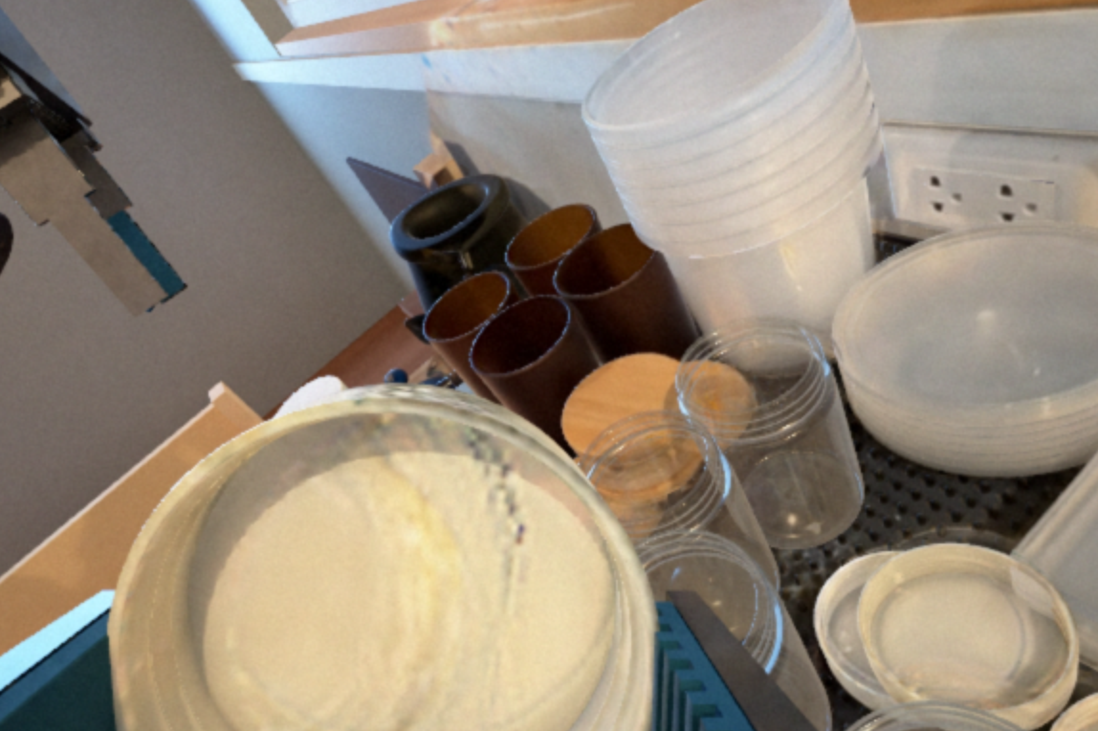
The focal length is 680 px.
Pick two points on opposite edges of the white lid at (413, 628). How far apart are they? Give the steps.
True size: about 6.1 cm
Edges: (107, 628), (659, 628)
Apparent size = 659 - 107 = 552 px
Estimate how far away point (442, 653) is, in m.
0.094
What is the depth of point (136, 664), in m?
0.079
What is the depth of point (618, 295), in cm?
39.6
